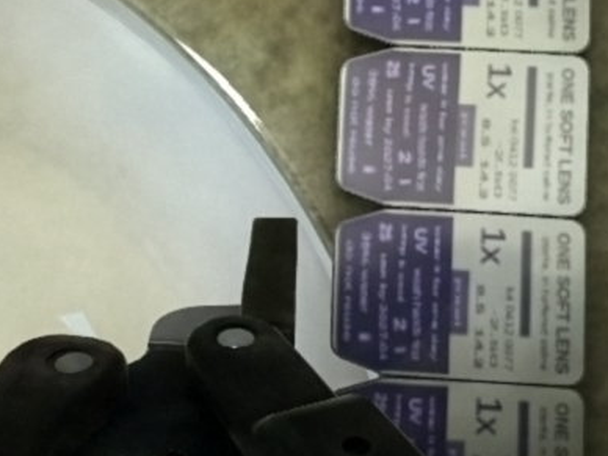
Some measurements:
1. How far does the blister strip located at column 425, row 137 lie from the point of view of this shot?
18.2 centimeters, roughly.
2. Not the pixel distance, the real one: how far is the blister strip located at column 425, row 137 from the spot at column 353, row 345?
Looks like 3.9 centimeters.
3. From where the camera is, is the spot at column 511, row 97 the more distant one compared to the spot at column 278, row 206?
No.
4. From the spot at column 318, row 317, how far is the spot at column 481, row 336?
Somewhere around 5.4 centimeters.
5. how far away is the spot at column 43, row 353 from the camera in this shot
The camera is 11.6 centimeters from the spot at column 43, row 353.
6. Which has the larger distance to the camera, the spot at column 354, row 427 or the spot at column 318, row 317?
That's the spot at column 318, row 317.
